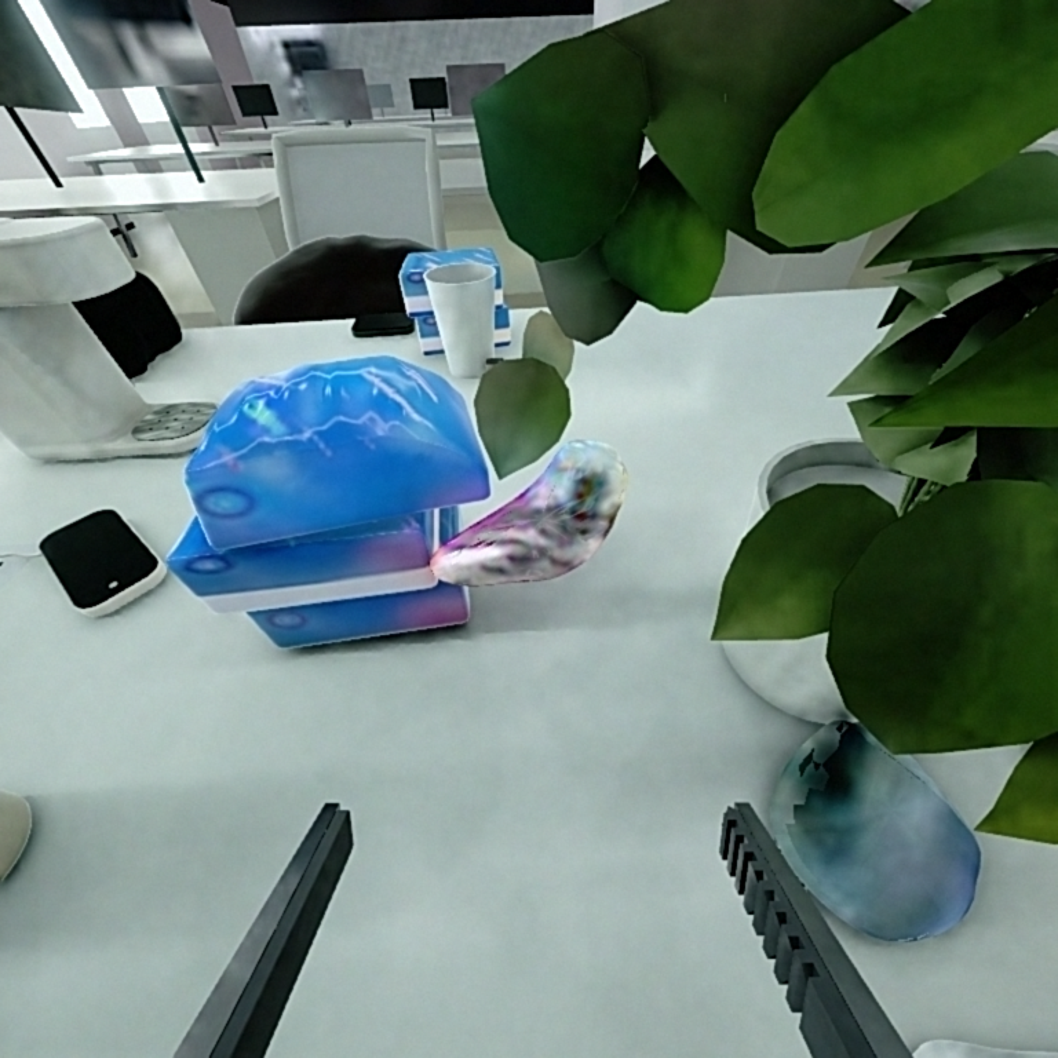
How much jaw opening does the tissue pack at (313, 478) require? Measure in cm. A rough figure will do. 9 cm
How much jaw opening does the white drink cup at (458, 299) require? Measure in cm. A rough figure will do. 7 cm
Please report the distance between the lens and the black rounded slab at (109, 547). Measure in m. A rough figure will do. 0.36 m
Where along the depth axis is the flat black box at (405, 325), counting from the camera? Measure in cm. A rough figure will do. 69 cm
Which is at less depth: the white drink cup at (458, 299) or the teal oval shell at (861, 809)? The teal oval shell
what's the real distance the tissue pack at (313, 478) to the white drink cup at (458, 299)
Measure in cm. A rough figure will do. 39 cm
